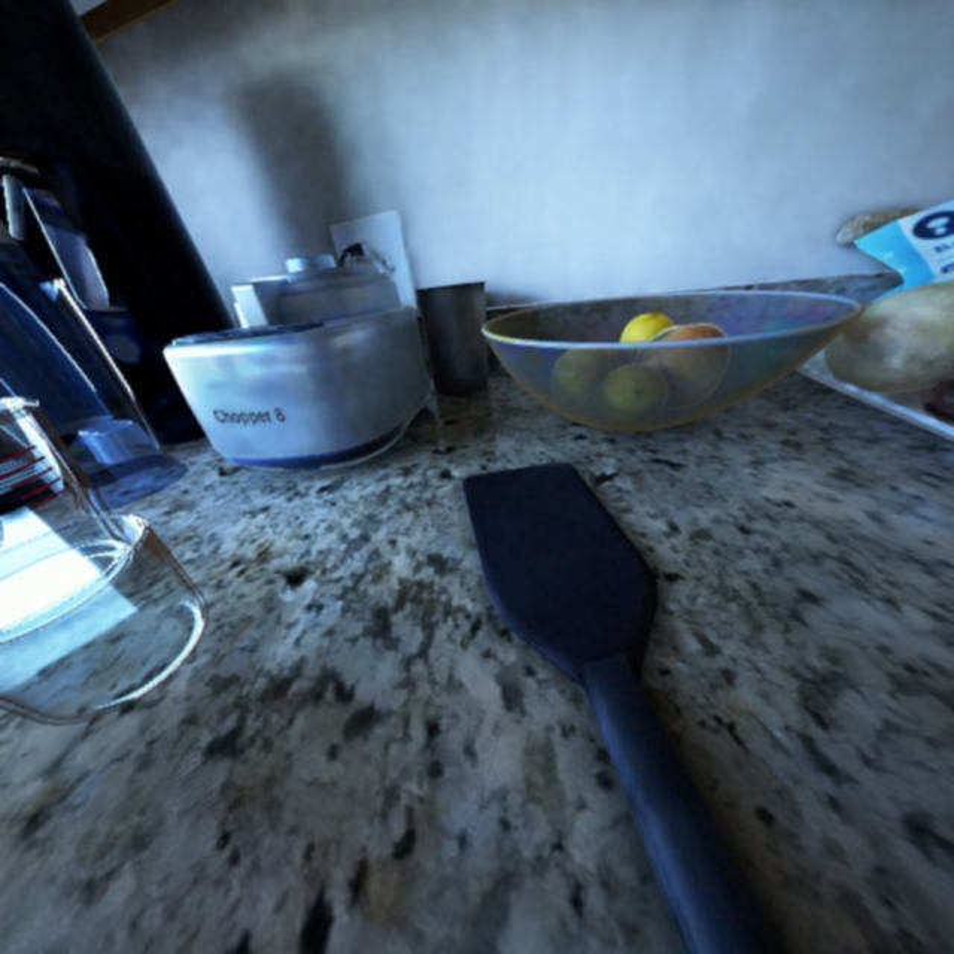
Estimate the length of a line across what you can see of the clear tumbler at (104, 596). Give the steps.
Physical span ≈ 8.9 cm
Opposite edges: (104, 515), (104, 715)
Apparent span = 715 − 515 = 200 px
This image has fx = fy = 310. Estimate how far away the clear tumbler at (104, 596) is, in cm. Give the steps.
Depth = focal length × physical span / apparent span = 310 × 8.9 / 200 = 13.8 cm
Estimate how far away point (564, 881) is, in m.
0.090
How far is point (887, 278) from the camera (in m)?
0.350
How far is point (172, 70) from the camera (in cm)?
43.4
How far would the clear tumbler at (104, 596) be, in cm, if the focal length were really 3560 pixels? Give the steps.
Depth = focal length × physical span / apparent span = 3560 × 8.9 / 200 = 158.4 cm
